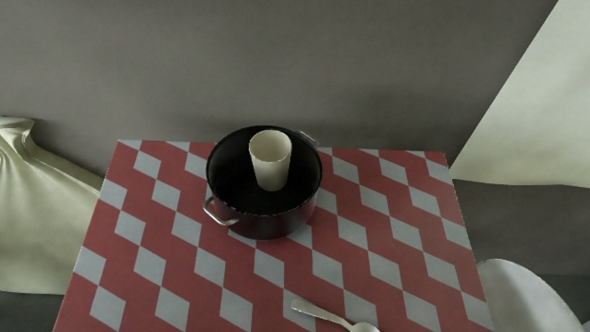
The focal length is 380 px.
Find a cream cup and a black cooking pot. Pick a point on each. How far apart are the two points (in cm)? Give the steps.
Cream cup: at (278, 149), depth: about 64.2 cm
Black cooking pot: at (230, 176), depth: about 67.1 cm
Difference across the image: about 9.6 cm
Depth difference = 67.1 - 64.2 = 2.9 cm
Distance = sqrt(difference across the image^2 + depth difference^2) = sqrt(9.6^2 + 2.9^2) = 10.0 cm
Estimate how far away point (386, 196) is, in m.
0.667
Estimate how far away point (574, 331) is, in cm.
55.8
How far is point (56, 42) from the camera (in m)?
0.640
